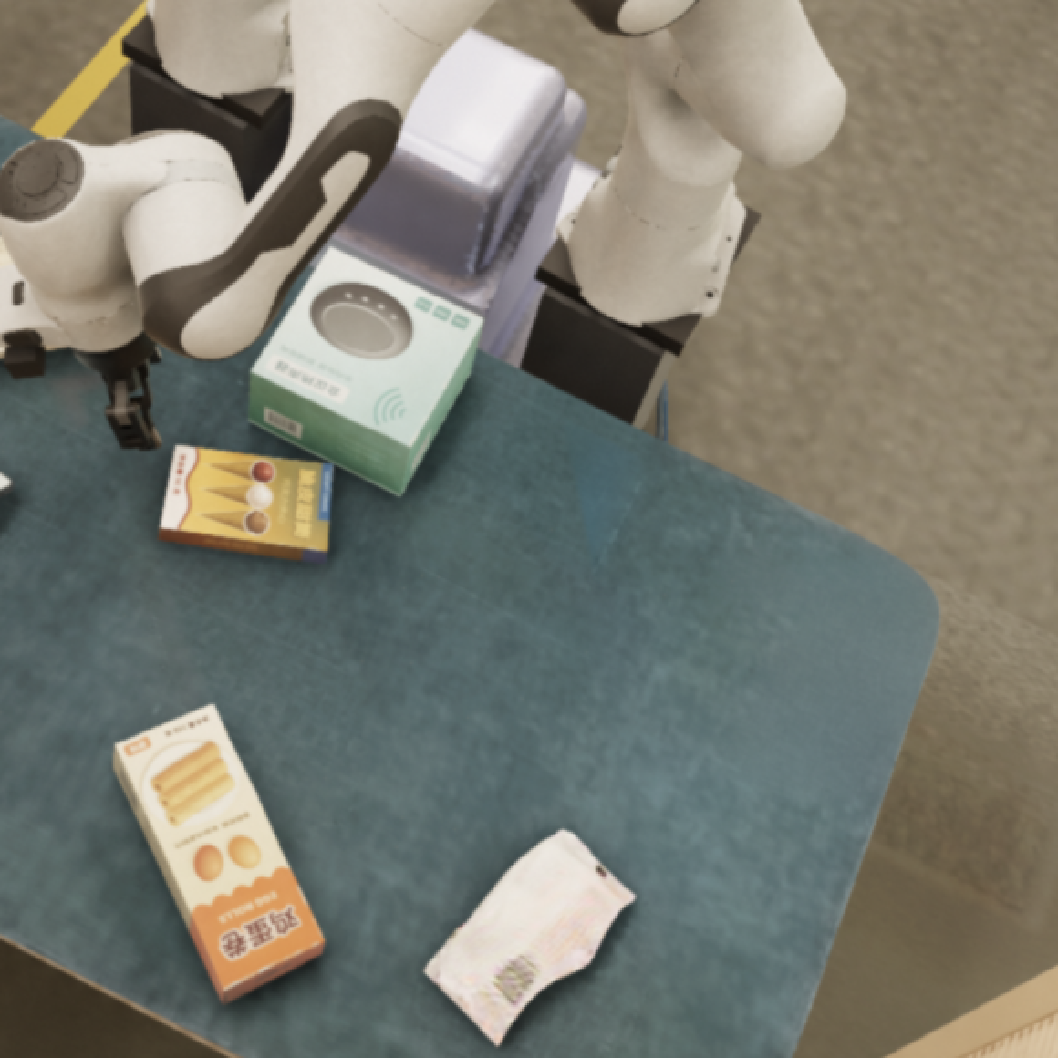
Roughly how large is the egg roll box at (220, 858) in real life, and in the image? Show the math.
Actual size ≈ 22.5 cm
Endpoints: (159, 726), (276, 977)
Size in the image = √((276 − 159)² + (977 − 726)²) = 277 px
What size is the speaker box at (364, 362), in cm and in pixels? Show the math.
Actual size ≈ 18.2 cm
Endpoints: (318, 455), (404, 283)
Size in the image = √((404 − 318)² + (455 − 283)²) = 192 px
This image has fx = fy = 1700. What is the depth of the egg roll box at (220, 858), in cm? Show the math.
Depth = focal length × actual size / size in the image = 1700 × 22.5 / 277 = 138.1 cm
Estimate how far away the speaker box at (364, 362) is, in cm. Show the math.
Depth = focal length × actual size / size in the image = 1700 × 18.2 / 192 = 161.1 cm
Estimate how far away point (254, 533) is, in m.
1.527
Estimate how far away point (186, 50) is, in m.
1.739
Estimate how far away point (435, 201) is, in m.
1.816
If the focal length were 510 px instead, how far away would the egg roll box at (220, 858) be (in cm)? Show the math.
Depth = focal length × actual size / size in the image = 510 × 22.5 / 277 = 41.4 cm
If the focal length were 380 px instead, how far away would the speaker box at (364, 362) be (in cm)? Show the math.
Depth = focal length × actual size / size in the image = 380 × 18.2 / 192 = 36.0 cm
